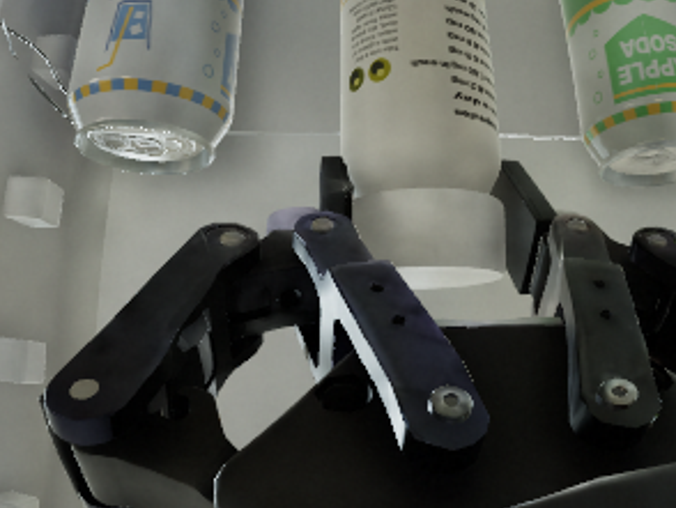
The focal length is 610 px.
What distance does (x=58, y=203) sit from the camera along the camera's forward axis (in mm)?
220

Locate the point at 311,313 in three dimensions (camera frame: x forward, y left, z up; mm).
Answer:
(128, 5, -13)

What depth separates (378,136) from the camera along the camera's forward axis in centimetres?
14.7

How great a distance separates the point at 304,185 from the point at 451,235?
13.1cm

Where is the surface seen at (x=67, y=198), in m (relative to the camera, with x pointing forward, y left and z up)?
(0.251, 0.120, 0.023)

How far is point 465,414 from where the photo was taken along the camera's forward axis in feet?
0.244

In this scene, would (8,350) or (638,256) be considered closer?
(638,256)

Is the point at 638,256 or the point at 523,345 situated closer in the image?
the point at 523,345

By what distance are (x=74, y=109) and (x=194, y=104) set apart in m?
0.046

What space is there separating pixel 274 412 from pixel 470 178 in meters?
0.140

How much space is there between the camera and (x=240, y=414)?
244 millimetres

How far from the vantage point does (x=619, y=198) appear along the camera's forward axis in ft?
0.847

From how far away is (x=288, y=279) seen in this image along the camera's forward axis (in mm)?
121

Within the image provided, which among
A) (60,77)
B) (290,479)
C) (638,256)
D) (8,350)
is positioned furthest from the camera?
(60,77)

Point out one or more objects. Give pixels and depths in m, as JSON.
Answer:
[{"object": "small white bottle", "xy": [431, 10], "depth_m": 0.149}, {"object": "green can", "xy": [640, 21], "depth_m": 0.206}, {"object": "blue-white can", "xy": [152, 65], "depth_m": 0.193}]

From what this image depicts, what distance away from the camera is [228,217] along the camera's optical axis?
0.847ft

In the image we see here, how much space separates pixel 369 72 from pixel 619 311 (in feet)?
0.295

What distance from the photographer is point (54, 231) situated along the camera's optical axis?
0.790ft
